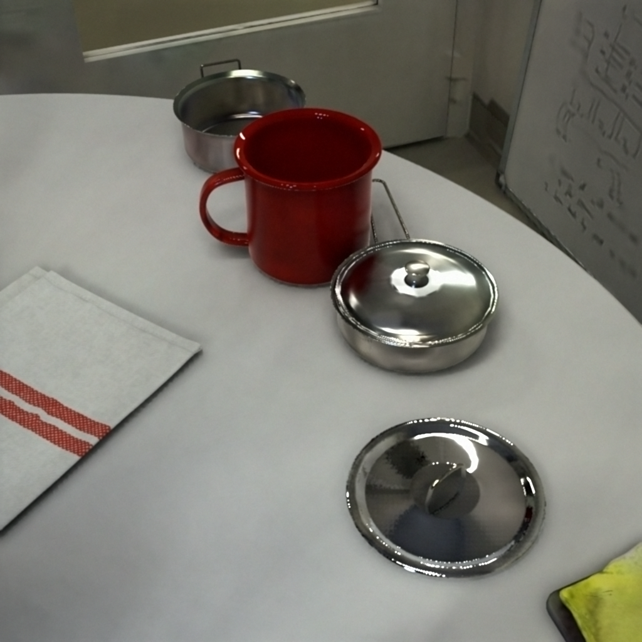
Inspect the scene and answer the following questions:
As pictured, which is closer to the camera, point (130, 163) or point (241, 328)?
point (241, 328)

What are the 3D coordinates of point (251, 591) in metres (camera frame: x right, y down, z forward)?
(-0.032, 0.125, 0.431)

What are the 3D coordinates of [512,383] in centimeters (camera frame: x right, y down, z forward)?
(10.9, 3.5, 52.7)

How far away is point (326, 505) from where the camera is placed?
18.36 inches

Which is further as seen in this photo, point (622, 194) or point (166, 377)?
point (622, 194)

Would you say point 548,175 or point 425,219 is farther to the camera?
point 548,175

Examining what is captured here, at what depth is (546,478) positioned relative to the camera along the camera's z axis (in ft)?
1.565

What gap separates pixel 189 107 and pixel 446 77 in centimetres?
139.4

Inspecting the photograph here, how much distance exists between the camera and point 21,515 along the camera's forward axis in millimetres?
465

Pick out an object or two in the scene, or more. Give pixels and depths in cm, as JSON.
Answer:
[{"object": "lidded steel pot", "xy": [457, 307], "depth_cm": 52.5}, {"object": "small steel pan", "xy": [379, 358], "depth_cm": 52.9}, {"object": "red mug", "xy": [321, 202], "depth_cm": 54.7}]

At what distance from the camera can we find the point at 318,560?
17.43 inches

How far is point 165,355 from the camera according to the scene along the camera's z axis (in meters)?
0.542

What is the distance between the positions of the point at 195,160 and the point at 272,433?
0.270 m

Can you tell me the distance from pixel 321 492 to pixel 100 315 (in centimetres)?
19.0

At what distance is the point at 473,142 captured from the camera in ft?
6.876

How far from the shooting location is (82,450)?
1.600 ft

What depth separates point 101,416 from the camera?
507 mm

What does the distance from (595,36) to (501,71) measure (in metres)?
0.377
